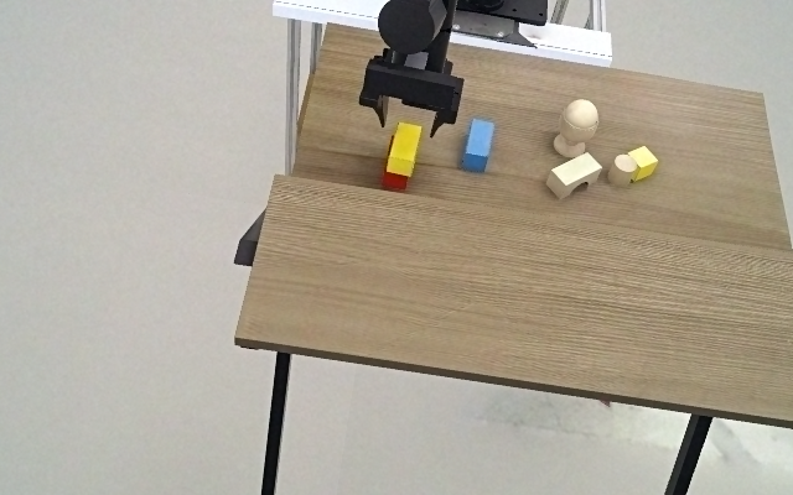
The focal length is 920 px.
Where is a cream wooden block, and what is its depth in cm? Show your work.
Location: (561, 180)
Edge pixels: (548, 188), (598, 163)
Size in pixels = √((598 − 548)² + (188 − 163)²) = 56 px
Real size ≈ 6.9 cm
Depth = focal length × real size ÷ size in pixels = 920 × 6.9 ÷ 56 = 113.4 cm
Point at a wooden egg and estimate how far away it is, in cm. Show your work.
Location: (585, 110)
Edge pixels: (565, 113), (596, 113)
Size in pixels = 596 − 565 = 31 px
Real size ≈ 3.9 cm
Depth = focal length × real size ÷ size in pixels = 920 × 3.9 ÷ 31 = 115.7 cm
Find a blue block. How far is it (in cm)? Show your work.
Location: (473, 161)
Edge pixels: (473, 170), (483, 121)
Size in pixels = √((483 − 473)² + (170 − 121)²) = 50 px
Real size ≈ 6.7 cm
Depth = focal length × real size ÷ size in pixels = 920 × 6.7 ÷ 50 = 123.3 cm
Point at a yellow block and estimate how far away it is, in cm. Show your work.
Location: (408, 135)
Edge pixels: (398, 174), (410, 123)
Size in pixels = √((410 − 398)² + (174 − 123)²) = 52 px
Real size ≈ 6.6 cm
Depth = focal length × real size ÷ size in pixels = 920 × 6.6 ÷ 52 = 116.8 cm
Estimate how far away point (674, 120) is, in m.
1.265
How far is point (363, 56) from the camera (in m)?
1.272
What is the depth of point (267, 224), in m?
0.920
